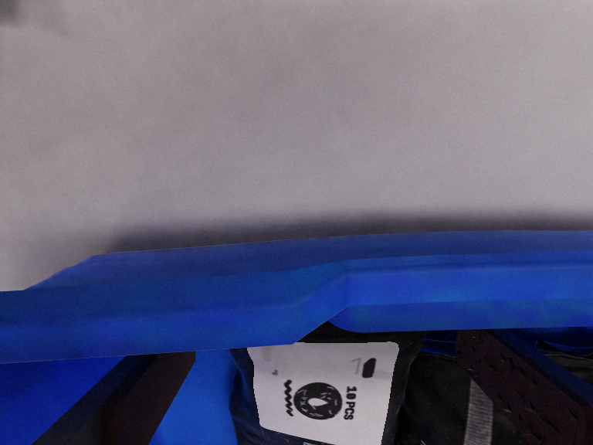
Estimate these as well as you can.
How should I move, left or right, to get my gripper in line with the spot at pixel column 404, row 103? Answer in a sentence.
Compared with the jaws, the spot at pixel column 404, row 103 is off to the right.

How should I move, left or right, to get my gripper in line with the spot at pixel column 269, row 100? Answer in a sentence.
Compared with the jaws, the spot at pixel column 269, row 100 is off to the left.

Could you estimate how far the spot at pixel column 326, row 170 is from the fingertips of the gripper? I need it in cm. Answer in a sentence.
The Euclidean distance from the gripper fingertips to the spot at pixel column 326, row 170 is 6.2cm.

In the picture from the camera on the wrist, what's the up/down difference between the spot at pixel column 404, row 103 and the gripper's direction line? I need it in cm. Answer in a sentence.
Aligning the fingers with the spot at pixel column 404, row 103, as seen in the wrist camera, takes a vertical move of 8.3cm up.

Along the gripper's forward direction, how far do the fingertips have left to the spot at pixel column 404, row 103? I need it in cm. Answer in a sentence.
Along where the gripper points, the separation between its tips and the spot at pixel column 404, row 103 is 1.0cm.

